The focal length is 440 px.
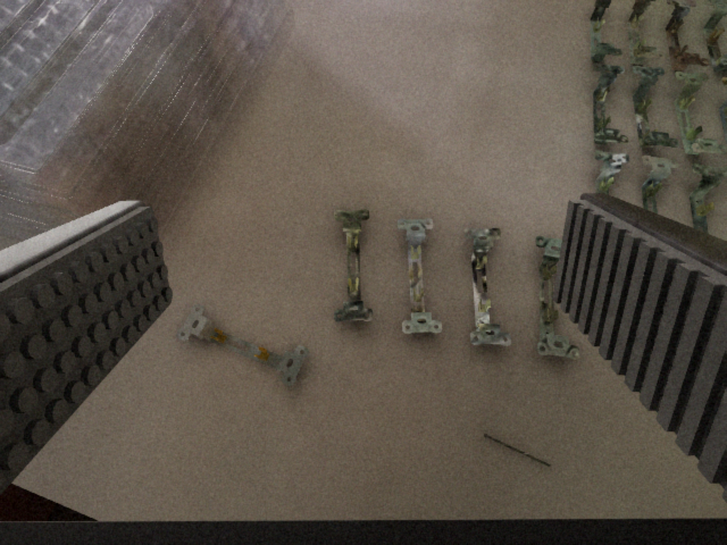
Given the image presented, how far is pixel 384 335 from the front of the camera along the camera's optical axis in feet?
1.199

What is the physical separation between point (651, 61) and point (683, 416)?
1.858 ft

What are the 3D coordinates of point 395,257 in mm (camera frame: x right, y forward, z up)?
(29, 395, 14)

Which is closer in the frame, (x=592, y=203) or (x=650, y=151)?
(x=592, y=203)

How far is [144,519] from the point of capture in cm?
31.4

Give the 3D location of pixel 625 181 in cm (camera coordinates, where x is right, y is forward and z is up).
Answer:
(24.9, 42.2, 8.7)

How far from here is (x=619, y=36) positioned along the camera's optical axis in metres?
0.503

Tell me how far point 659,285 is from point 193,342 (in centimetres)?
36.1

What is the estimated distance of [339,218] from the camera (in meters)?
0.385

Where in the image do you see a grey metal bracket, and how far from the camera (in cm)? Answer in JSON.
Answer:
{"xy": [258, 351], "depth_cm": 36.1}

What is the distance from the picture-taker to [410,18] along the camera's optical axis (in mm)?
524

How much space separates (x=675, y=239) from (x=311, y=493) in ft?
1.033

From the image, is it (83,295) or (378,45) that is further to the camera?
(378,45)

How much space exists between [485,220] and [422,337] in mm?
128

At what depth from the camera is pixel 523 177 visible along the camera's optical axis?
0.427 m

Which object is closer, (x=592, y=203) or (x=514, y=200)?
(x=592, y=203)

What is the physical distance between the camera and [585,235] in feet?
0.264

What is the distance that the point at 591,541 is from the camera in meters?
0.022
